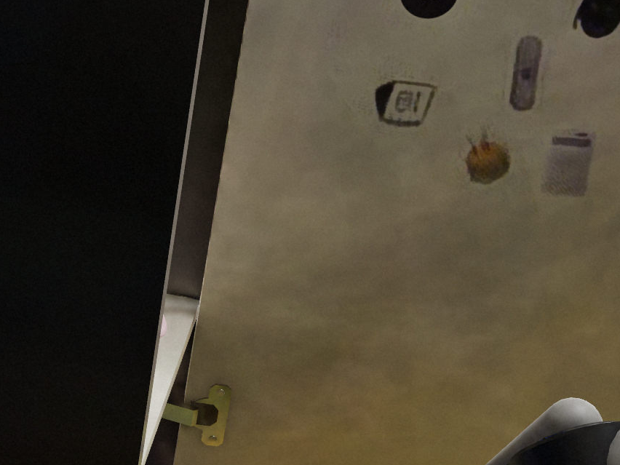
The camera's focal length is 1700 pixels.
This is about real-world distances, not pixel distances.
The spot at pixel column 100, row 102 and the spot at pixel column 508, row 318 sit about 1.9 feet from each other.
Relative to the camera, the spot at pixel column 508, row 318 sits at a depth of 4.5 feet.
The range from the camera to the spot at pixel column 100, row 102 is 2.9 feet.
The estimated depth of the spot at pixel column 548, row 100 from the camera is 4.2 feet.
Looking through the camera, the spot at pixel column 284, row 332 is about 4.5 feet away.
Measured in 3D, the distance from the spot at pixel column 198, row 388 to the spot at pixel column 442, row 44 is 1.2 feet.
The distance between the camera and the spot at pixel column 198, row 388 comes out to 4.6 feet.
